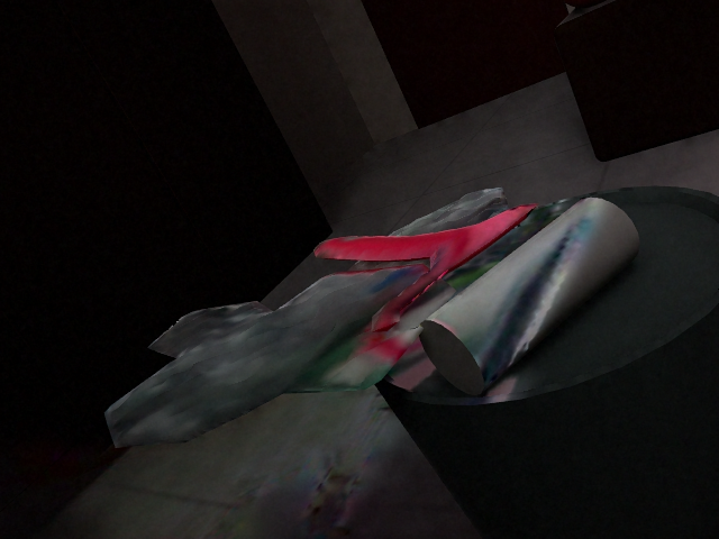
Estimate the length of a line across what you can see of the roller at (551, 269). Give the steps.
Real size ≈ 12.2 cm
Edges: (438, 369), (621, 209)
Size in the image = √((621 - 438)² + (369 - 209)²) = 243 px
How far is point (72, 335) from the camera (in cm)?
121.7
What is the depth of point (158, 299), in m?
1.393
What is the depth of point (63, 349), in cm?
119.7
